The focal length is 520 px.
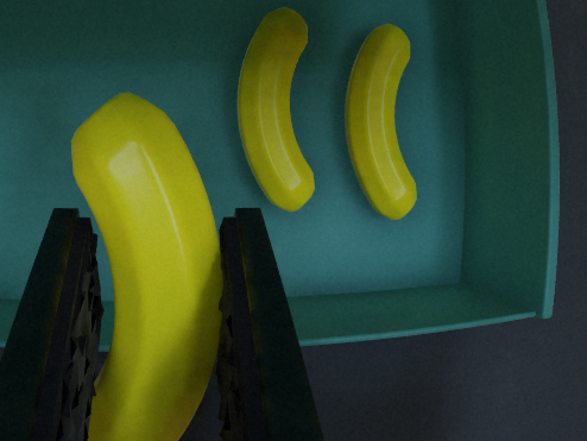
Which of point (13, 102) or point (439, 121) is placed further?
point (439, 121)

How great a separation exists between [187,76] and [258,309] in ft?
0.417

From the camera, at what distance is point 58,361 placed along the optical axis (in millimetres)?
55

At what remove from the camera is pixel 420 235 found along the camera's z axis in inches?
7.80

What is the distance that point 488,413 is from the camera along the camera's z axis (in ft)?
0.719

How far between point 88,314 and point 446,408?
18.5 centimetres

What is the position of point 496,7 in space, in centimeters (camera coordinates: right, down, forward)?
(7.7, -7.3, 16.9)

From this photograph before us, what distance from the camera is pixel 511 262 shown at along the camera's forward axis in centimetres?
17.3

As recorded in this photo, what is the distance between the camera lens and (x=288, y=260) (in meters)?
0.187

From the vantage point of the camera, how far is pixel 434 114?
196 mm

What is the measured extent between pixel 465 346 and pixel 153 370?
0.169m

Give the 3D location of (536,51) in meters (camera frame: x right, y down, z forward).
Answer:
(0.081, -0.051, 0.152)

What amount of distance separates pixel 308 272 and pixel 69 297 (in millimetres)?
131

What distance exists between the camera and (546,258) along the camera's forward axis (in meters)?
0.156

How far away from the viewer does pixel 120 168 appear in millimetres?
67

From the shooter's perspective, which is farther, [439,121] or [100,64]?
[439,121]

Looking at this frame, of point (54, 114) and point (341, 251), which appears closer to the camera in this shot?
point (54, 114)
